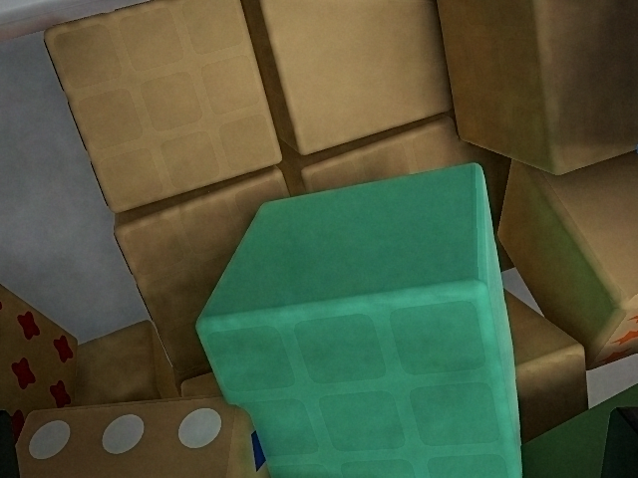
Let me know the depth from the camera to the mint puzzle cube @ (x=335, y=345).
It's about 13.0 cm away.

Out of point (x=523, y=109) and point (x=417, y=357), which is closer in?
The nearer one is point (x=417, y=357).

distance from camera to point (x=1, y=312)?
Estimated at 20.2 cm.

